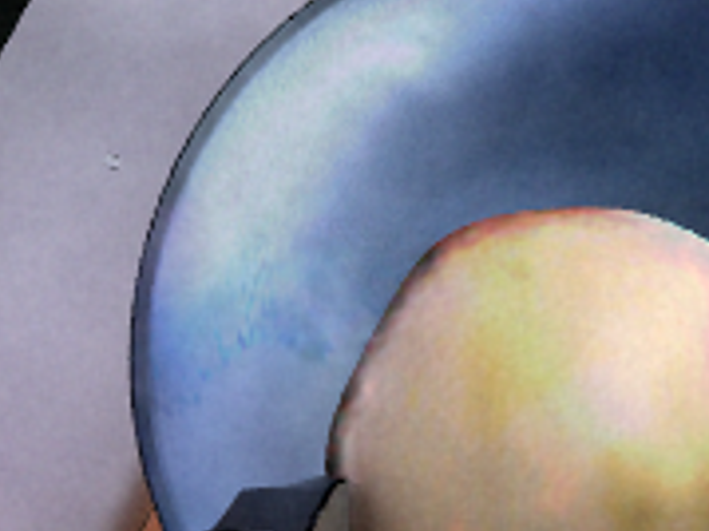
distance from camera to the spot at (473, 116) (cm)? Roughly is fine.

about 35 cm

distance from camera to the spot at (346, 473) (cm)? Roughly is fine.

about 21 cm

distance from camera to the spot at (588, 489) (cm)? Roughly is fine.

about 20 cm

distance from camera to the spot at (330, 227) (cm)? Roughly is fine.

about 35 cm

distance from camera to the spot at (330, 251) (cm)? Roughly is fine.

about 35 cm

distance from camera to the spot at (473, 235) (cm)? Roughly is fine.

about 22 cm

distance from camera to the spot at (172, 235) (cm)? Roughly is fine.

about 28 cm

